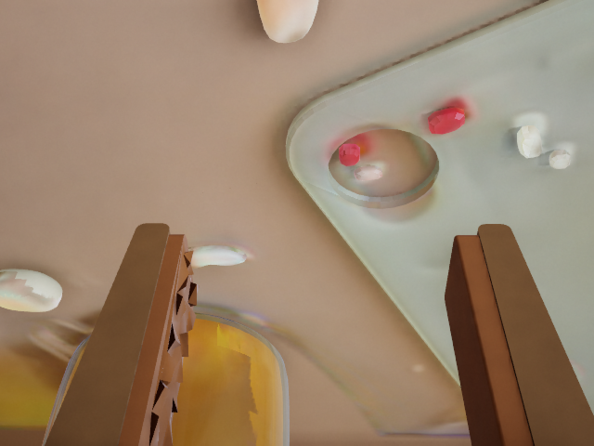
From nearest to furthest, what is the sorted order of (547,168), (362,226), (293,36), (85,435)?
(85,435), (293,36), (547,168), (362,226)

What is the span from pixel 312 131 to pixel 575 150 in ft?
0.236

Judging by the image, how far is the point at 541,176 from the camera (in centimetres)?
19.8

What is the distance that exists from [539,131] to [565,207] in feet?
0.109

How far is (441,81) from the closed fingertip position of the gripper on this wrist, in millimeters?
94

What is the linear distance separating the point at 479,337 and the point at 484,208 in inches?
5.38

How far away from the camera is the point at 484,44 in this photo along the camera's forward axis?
0.545 feet

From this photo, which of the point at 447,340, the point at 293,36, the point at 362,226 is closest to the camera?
the point at 293,36

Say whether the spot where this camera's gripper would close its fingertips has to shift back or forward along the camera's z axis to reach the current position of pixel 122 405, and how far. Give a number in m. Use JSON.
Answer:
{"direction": "back", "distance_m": 0.024}

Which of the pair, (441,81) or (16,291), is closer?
(441,81)

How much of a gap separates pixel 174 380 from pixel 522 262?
0.044 meters

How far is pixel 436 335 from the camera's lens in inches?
10.31

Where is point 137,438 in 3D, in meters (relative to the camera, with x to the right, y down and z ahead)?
(-0.015, 0.021, 0.069)

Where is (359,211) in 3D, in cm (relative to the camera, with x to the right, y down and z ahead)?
(1.9, -0.3, 21.1)

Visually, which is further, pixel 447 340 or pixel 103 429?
pixel 447 340

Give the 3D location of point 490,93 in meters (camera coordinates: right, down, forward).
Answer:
(0.049, -0.033, 0.177)

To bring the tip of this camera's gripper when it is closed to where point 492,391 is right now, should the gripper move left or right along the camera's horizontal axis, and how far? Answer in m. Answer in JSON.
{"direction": "right", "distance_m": 0.017}

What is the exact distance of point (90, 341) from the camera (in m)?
0.078

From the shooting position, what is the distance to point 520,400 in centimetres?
7.2

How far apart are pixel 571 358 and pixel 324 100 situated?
158 mm

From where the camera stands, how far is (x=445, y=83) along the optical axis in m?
0.175

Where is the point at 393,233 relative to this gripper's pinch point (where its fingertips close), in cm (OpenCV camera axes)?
(2.6, -0.3, 12.2)

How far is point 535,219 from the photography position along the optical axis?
0.696ft

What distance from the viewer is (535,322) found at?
3.11 inches

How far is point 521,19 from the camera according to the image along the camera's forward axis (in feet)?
0.532

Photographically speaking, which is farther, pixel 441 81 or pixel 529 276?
pixel 441 81
